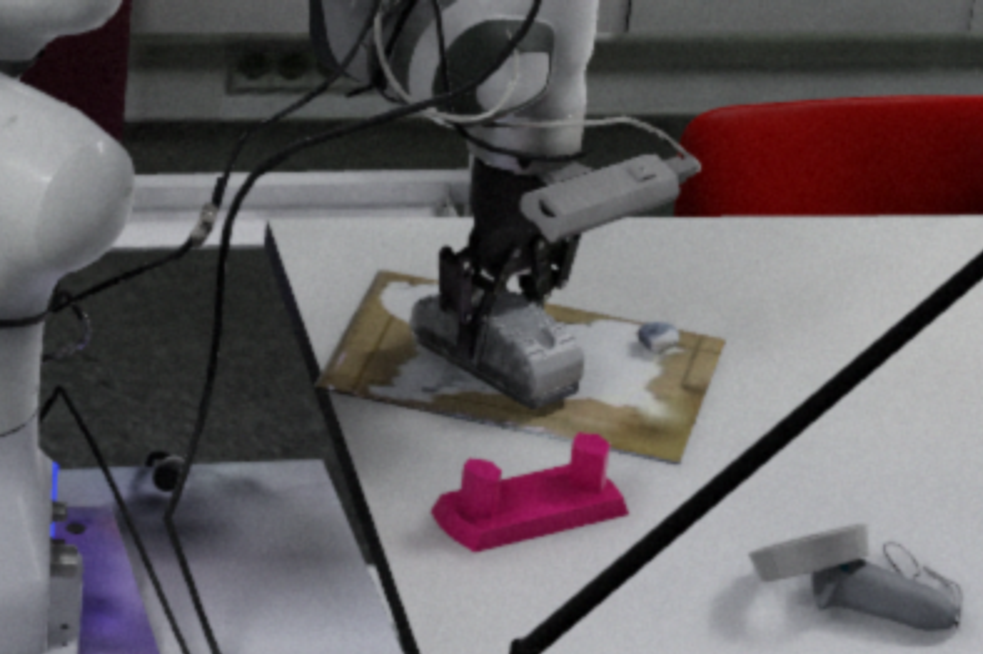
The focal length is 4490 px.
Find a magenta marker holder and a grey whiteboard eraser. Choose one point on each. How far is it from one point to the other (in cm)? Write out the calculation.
Magenta marker holder: pixel (577, 483), depth ≈ 337.3 cm
Grey whiteboard eraser: pixel (530, 378), depth ≈ 346.7 cm
Difference in the image plane ≈ 8.7 cm
Depth difference = 346.7 - 337.3 = 9.4 cm
Straight-line distance = √(difference in the image plane² + depth difference²) = √(8.7² + 9.4²) = 12.8 cm
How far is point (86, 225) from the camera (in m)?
2.91
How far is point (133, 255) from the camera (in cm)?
520.4
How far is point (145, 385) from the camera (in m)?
4.95
